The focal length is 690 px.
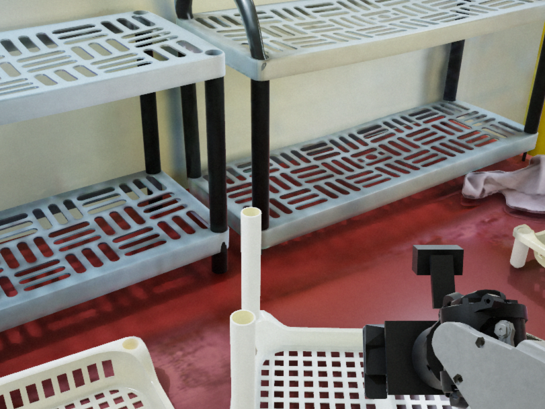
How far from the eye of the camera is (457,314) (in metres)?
0.48

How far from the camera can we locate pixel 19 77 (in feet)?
2.34

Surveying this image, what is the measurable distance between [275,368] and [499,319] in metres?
0.30

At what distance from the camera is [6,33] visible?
81.4 cm

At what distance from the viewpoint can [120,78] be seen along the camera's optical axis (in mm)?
695

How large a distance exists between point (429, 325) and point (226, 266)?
342 millimetres

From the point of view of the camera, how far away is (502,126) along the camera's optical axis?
1.19 metres

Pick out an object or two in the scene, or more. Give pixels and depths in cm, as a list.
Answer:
- white basket (312,339): 74.9 cm

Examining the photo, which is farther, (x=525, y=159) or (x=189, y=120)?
(x=525, y=159)

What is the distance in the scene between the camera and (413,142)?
115.5cm

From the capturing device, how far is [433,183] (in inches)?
42.01

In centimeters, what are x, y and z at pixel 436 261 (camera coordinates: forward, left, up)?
(62.0, -14.8, -5.1)

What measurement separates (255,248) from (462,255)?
0.646 ft

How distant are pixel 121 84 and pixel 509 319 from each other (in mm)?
435

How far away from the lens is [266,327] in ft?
2.41

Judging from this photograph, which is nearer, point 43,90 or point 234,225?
point 43,90

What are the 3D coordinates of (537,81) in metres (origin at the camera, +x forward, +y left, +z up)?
(1.125, -0.432, 0.200)

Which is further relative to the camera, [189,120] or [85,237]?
[189,120]
